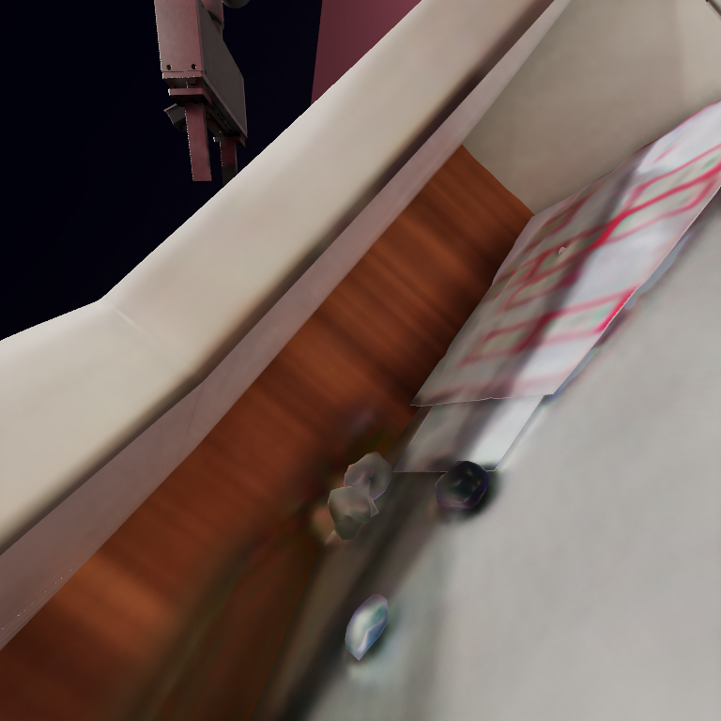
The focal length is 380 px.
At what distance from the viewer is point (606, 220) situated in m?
0.230

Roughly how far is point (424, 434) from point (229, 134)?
52.3 cm

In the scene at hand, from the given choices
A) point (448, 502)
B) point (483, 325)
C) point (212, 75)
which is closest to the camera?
point (448, 502)

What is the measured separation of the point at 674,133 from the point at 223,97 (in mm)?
471

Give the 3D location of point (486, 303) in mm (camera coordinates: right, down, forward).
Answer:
(104, -47, 315)

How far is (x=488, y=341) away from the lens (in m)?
0.260

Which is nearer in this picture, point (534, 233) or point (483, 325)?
point (483, 325)

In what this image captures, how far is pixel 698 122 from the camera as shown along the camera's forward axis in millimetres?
216

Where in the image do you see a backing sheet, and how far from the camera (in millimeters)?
[483, 420], 202 millimeters

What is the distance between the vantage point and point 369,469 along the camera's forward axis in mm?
238

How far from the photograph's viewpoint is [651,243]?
0.580 ft

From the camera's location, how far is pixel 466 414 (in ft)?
0.730

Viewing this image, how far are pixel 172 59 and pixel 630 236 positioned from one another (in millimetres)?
472

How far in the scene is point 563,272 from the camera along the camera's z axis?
0.758ft

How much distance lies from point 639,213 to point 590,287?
0.051 metres

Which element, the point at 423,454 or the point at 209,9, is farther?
the point at 209,9

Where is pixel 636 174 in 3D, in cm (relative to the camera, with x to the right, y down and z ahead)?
(17.1, -11.6, 23.7)

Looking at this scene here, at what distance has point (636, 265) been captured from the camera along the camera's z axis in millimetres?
177
